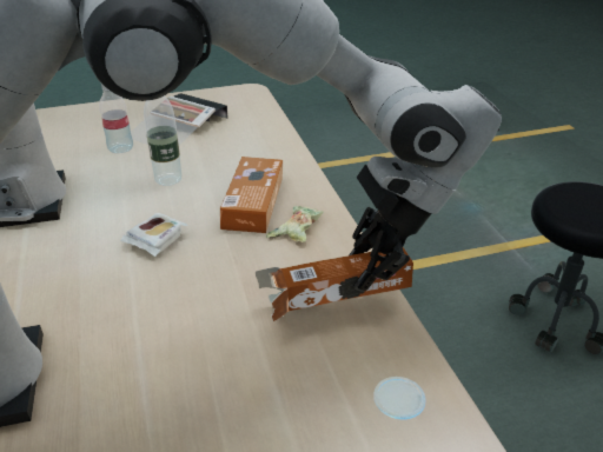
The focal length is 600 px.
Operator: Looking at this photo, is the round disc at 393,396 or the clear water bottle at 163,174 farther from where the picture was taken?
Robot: clear water bottle
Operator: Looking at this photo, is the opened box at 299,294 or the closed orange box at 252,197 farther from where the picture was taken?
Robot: closed orange box
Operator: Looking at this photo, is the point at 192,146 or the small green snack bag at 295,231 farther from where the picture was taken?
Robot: point at 192,146
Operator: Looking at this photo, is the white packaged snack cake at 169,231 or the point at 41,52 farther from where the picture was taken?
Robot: white packaged snack cake at 169,231
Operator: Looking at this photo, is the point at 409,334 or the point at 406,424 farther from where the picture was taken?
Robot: point at 409,334
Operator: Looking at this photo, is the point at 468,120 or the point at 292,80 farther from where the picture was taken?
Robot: point at 468,120
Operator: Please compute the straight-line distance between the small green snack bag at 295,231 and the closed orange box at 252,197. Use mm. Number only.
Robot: 114
